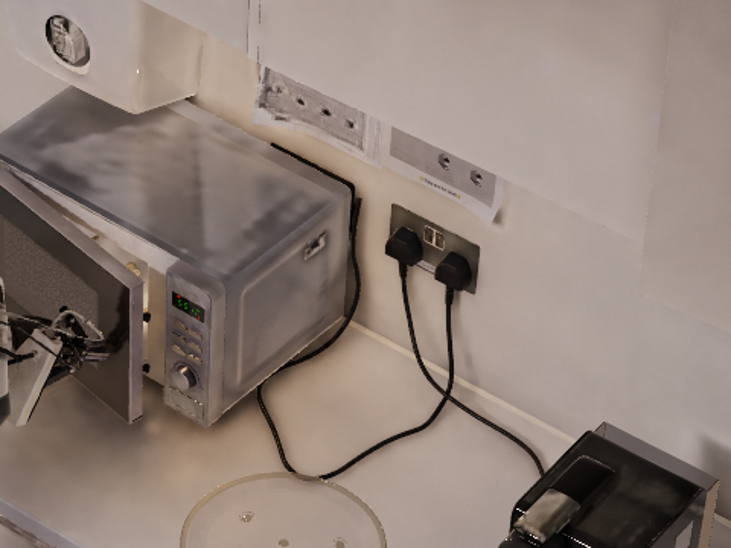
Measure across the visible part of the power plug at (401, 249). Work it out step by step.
True size ≈ 4.9 cm
Edge pixels: (389, 237), (415, 263)
Apparent size = sqrt((415 - 389)^2 + (263 - 237)^2) = 37 px
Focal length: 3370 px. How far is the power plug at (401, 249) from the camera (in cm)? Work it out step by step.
Distance = focal length * true size / apparent size = 3370 * 4.9 / 37 = 446.3 cm
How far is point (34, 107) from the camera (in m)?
4.93
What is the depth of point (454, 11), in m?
3.87
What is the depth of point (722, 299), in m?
3.75
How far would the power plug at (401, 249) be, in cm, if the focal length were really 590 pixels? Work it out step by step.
Distance = focal length * true size / apparent size = 590 * 4.9 / 37 = 78.1 cm
